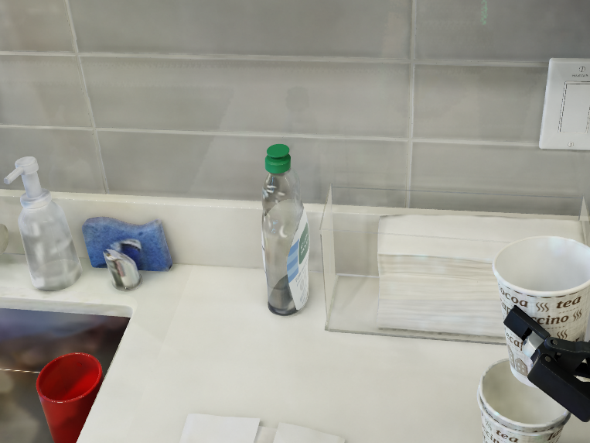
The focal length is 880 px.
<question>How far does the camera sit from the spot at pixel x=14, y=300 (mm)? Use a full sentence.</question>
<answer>From the viewpoint of this photo, the spot at pixel x=14, y=300 is 1195 mm away.</answer>
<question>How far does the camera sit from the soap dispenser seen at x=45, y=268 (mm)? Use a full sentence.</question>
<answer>From the viewpoint of this photo, the soap dispenser seen at x=45, y=268 is 1174 mm away.</answer>
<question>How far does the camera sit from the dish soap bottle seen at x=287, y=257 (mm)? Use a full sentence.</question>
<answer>From the viewpoint of this photo, the dish soap bottle seen at x=287, y=257 is 1066 mm away.</answer>
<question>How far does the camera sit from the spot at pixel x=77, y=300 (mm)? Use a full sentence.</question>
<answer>From the viewpoint of this photo, the spot at pixel x=77, y=300 is 1178 mm away.</answer>
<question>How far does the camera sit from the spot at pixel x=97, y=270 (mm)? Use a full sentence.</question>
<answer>From the viewpoint of this photo, the spot at pixel x=97, y=270 is 1228 mm away.</answer>
